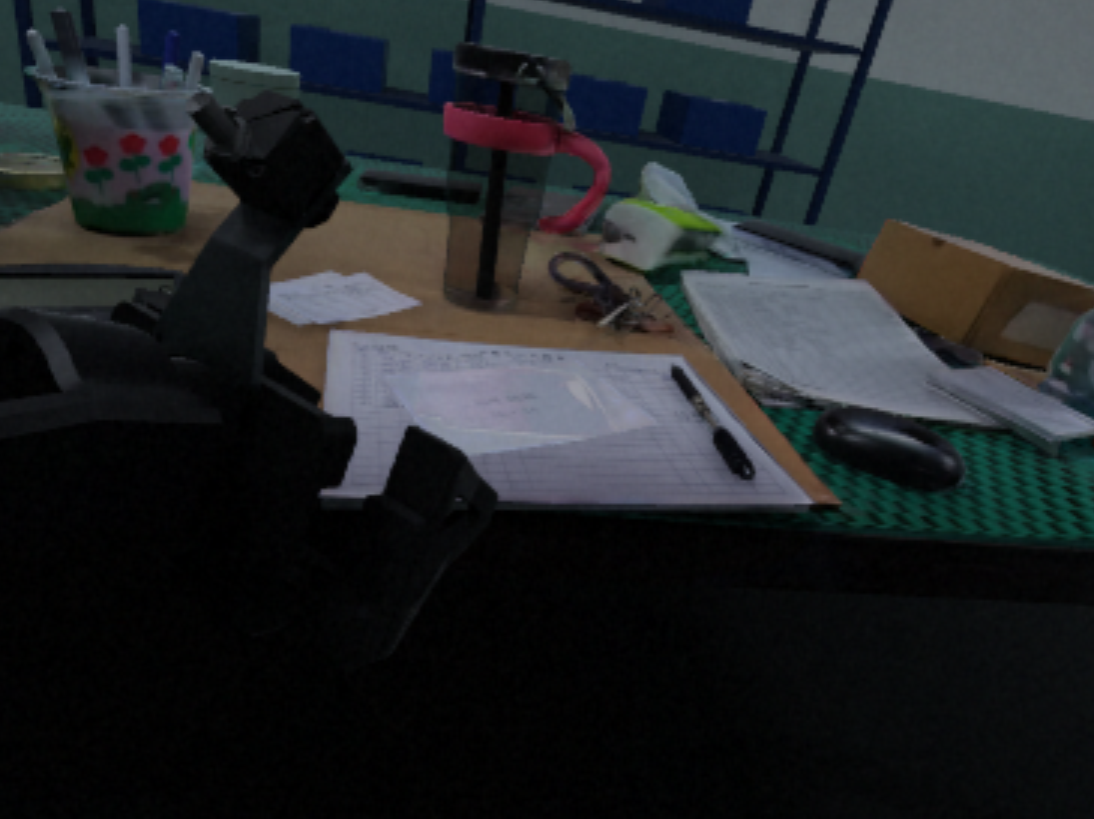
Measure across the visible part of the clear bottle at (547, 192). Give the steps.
Real span ≈ 12.8 cm
Opposite edges: (446, 192), (605, 192)
Span in pixels = 605 - 446 = 159 px
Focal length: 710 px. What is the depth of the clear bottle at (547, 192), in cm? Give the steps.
Depth = focal length * real span / span in pixels = 710 * 12.8 / 159 = 57.2 cm
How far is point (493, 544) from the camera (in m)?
0.38
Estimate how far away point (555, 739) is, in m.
1.13
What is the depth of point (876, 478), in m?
0.46
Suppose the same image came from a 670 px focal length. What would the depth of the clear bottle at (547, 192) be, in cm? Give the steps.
Depth = focal length * real span / span in pixels = 670 * 12.8 / 159 = 53.9 cm
